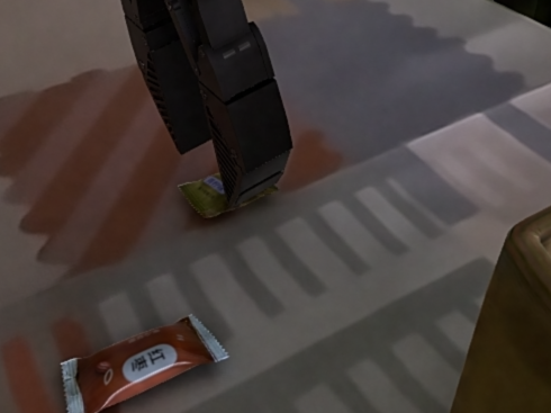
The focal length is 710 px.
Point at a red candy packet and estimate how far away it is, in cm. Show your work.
Position in the image: (124, 380)
Endpoints: (66, 396), (209, 330)
Size in the image = √((209 - 66)² + (396 - 330)²) = 157 px
Actual size ≈ 6.3 cm
Distance from the camera = focal length × actual size / size in the image = 710 × 6.3 / 157 = 28.5 cm
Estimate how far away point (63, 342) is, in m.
0.310
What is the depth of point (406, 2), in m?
0.572
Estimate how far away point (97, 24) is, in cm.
54.7
